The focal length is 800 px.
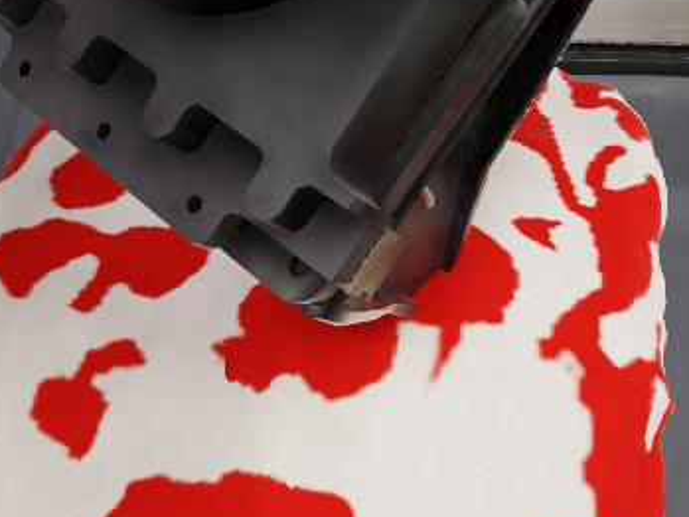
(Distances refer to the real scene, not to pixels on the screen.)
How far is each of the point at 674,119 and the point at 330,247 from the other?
1.299ft

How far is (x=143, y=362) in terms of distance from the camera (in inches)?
7.50

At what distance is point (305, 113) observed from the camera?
9.1 centimetres

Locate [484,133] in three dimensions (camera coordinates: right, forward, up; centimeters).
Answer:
(2.7, 15.3, 2.4)

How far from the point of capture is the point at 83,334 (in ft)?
0.640

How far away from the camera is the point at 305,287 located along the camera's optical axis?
0.107 metres

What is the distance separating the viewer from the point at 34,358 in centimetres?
19.5

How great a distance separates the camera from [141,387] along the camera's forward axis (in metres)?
0.189

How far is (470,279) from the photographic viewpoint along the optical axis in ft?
0.596

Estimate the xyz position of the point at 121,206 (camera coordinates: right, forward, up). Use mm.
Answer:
(-59, 224, 13)

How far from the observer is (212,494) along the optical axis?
17.5 cm

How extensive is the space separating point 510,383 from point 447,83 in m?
0.085

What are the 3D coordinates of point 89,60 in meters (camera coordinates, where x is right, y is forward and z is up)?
(-0.033, 0.112, 0.026)

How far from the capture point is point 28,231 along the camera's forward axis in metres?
0.220
